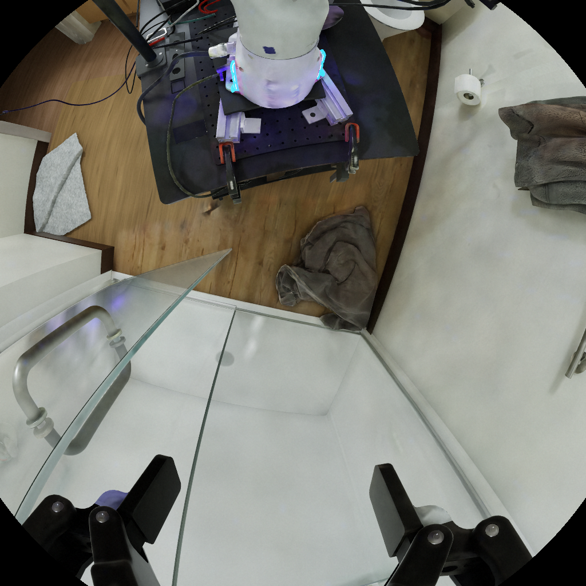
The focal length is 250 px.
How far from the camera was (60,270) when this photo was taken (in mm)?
711

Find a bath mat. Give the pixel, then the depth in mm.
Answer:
[66,214], 1001 mm

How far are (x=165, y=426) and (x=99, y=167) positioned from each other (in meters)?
1.534

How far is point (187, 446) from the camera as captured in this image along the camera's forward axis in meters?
1.073

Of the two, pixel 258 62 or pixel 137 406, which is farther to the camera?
pixel 137 406

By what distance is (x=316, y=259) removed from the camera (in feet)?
3.872

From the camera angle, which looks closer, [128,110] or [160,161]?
[160,161]

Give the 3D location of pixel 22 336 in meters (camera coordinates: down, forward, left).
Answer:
(0.162, 0.502, 1.002)

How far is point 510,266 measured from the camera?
53.3 cm

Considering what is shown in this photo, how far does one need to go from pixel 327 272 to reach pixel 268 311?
1.246ft

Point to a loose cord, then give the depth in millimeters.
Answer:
(215, 193), 467 millimeters

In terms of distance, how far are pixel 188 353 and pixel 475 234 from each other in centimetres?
156.0

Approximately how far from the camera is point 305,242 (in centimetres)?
117.0

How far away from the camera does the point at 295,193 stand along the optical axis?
116.0 centimetres

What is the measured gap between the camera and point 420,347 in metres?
0.893

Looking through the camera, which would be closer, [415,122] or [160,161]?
[160,161]

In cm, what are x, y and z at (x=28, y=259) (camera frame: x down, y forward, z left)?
(-14.6, 61.8, 114.9)

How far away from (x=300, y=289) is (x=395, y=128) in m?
0.958

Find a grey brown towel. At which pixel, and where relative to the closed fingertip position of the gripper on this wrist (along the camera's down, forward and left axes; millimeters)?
[347, 277], offset (-160, 1150, -290)

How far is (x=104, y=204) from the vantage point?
104.2 centimetres

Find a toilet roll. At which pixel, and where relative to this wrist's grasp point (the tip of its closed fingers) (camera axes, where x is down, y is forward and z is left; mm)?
[462, 89], offset (-901, 485, -695)
